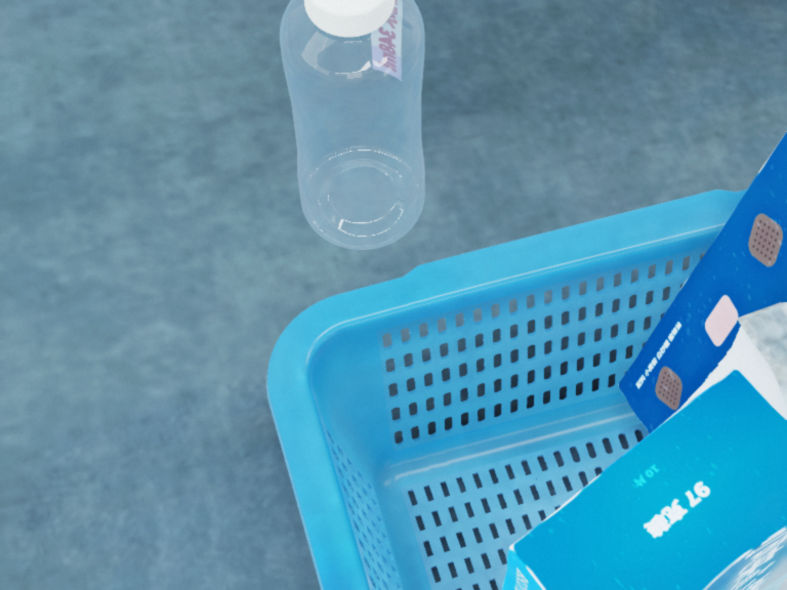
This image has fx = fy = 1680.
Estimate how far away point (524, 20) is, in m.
0.850
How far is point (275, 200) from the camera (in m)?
0.805
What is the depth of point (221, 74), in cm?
83.8
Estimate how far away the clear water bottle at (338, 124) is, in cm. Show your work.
True size ~ 5.5 cm
Endpoints: (294, 124), (421, 124)
Size in pixels = 421 - 294 = 127 px
Depth = focal length * true size / size in pixels = 1680 * 5.5 / 127 = 72.8 cm
